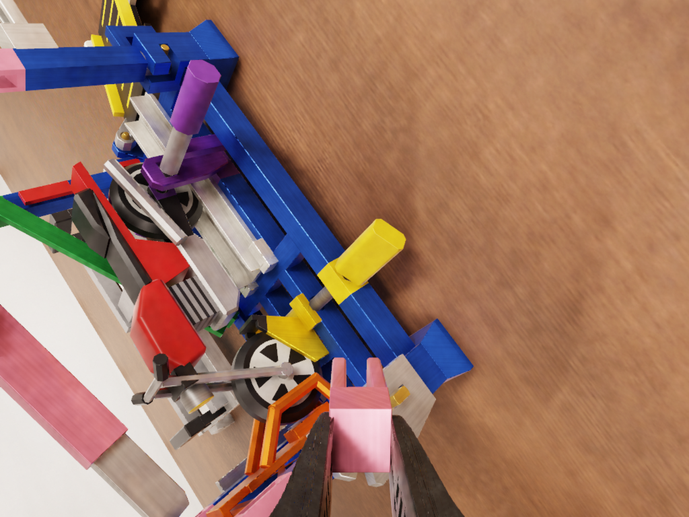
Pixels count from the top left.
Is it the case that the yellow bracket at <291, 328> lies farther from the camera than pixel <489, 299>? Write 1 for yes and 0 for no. 1
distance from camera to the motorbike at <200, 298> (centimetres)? around 22.9 cm
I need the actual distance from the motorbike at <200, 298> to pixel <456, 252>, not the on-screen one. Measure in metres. around 0.124 m
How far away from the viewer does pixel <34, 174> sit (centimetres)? around 55.0 cm
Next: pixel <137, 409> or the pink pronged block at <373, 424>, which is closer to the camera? the pink pronged block at <373, 424>
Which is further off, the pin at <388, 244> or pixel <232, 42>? pixel <232, 42>
